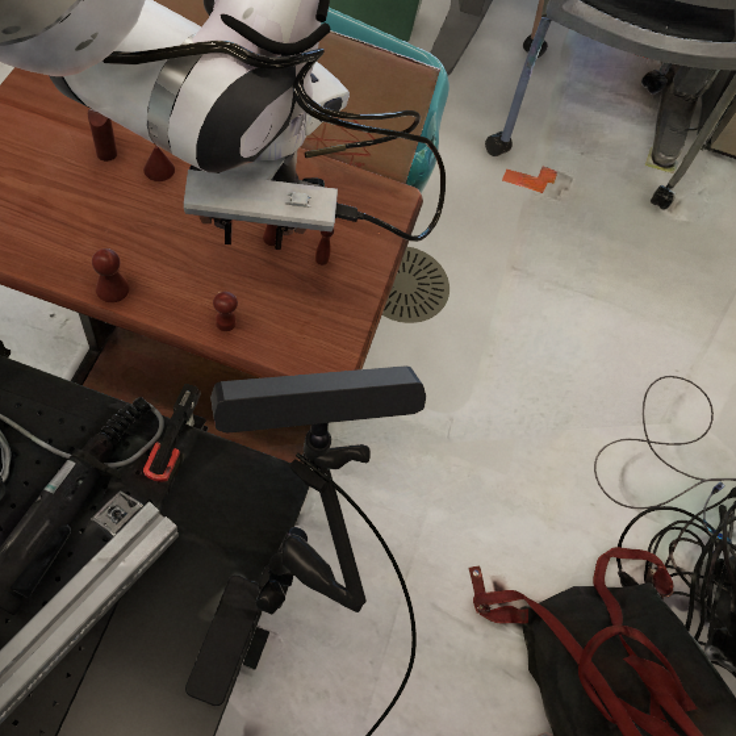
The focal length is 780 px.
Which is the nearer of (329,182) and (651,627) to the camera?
(329,182)

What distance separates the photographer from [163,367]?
165.8 cm

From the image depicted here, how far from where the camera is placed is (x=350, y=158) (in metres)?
1.09

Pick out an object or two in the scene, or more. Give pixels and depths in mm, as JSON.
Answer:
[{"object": "rucksack", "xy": [597, 652], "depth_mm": 1466}, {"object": "tall brown cylinder", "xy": [107, 153], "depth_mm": 1005}]

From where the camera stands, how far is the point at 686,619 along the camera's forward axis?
1579mm

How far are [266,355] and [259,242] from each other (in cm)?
16.3

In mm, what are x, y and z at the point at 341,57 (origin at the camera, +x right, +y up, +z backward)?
(-35, 398, -987)

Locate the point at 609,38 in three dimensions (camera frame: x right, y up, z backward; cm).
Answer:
(56.2, 76.8, -180.5)

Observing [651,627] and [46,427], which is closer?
[46,427]

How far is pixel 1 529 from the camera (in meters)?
0.81

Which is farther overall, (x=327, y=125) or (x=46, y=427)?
(x=327, y=125)

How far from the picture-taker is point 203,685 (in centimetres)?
76.8

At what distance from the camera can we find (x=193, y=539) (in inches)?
32.79

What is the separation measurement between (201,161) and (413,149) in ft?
1.74

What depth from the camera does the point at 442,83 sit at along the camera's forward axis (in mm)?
1140

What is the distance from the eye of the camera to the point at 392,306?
1.87m

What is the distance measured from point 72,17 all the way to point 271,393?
1.063 feet

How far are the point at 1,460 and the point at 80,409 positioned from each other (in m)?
0.10
